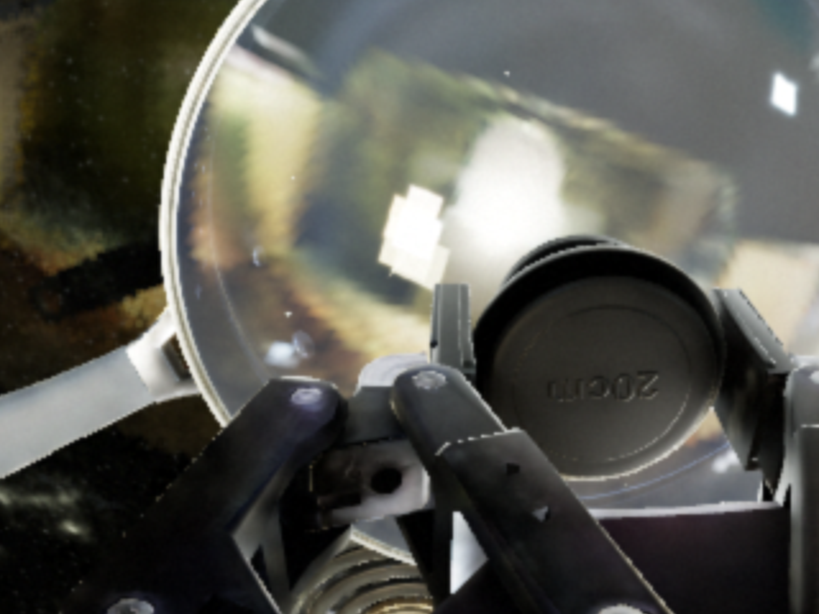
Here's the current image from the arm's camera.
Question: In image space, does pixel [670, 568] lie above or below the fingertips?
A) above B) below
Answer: B) below

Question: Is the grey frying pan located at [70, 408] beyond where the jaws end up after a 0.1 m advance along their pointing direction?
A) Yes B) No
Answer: B) No

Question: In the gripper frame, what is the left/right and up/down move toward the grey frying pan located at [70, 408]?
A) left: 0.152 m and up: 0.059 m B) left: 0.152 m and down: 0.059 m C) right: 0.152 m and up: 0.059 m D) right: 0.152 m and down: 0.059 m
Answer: B) left: 0.152 m and down: 0.059 m

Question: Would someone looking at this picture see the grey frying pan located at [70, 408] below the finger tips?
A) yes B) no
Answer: A) yes

